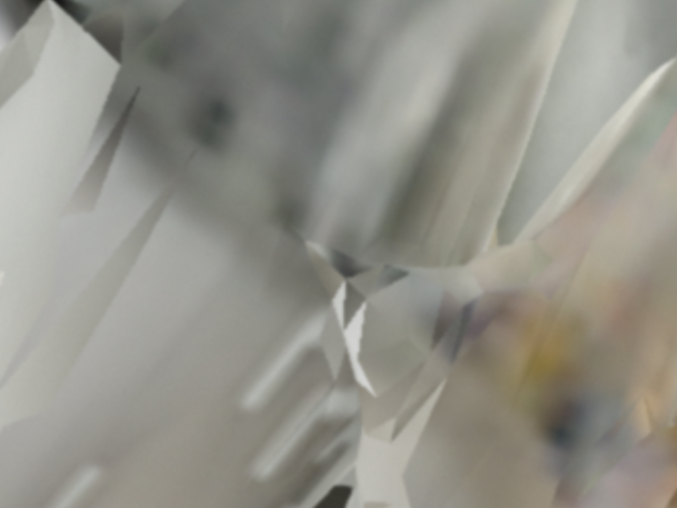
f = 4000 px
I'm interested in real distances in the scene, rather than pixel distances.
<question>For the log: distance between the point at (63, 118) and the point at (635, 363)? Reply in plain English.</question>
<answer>The straight-line distance between the point at (63, 118) and the point at (635, 363) is 11 centimeters.</answer>
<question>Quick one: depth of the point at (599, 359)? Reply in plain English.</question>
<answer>The photo places the point at (599, 359) at a depth of 71 centimeters.</answer>
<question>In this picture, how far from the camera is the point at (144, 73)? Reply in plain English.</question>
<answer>In camera coordinates, the point at (144, 73) has a depth of 70 centimeters.</answer>
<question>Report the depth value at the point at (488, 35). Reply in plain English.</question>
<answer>The point at (488, 35) is at a depth of 71 centimeters.</answer>
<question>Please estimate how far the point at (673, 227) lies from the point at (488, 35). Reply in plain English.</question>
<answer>The estimated distance from the point at (488, 35) to the point at (673, 227) is 5 centimeters.</answer>
